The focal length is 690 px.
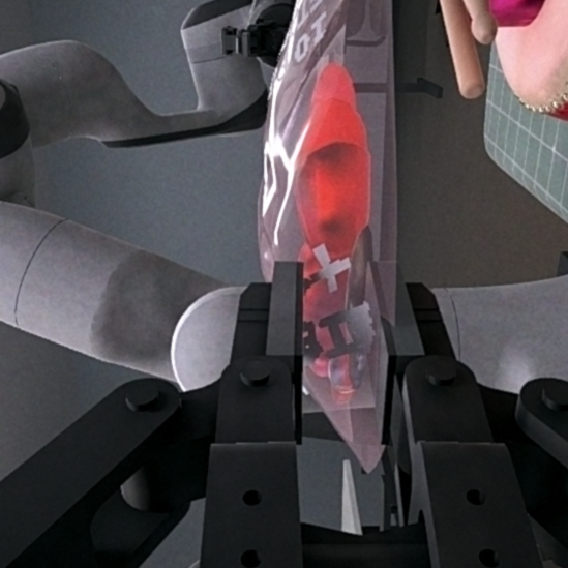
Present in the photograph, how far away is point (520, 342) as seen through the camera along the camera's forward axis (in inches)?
23.49

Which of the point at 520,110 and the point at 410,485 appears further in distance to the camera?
the point at 520,110

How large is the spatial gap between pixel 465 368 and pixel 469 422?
1.3 cm

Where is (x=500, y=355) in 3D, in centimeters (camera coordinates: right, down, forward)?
(18.8, 6.2, 59.8)

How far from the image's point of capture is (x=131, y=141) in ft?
2.794

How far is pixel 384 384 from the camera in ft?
0.426

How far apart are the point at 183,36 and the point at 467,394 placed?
0.895m

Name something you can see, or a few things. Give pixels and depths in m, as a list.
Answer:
- clear bag [350,102]: 0.139 m

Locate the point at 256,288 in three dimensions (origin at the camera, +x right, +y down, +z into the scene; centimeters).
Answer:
(-0.6, 0.1, 15.1)

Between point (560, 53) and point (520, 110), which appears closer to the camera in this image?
point (560, 53)

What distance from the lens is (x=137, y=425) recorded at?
0.108 metres

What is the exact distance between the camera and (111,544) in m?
0.113

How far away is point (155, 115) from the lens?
0.867 m

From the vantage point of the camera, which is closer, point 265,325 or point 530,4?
point 265,325

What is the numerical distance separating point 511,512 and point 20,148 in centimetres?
65.8

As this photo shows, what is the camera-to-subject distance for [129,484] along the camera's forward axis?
116mm

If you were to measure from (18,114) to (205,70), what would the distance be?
0.335 meters

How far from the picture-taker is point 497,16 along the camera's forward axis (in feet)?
1.447
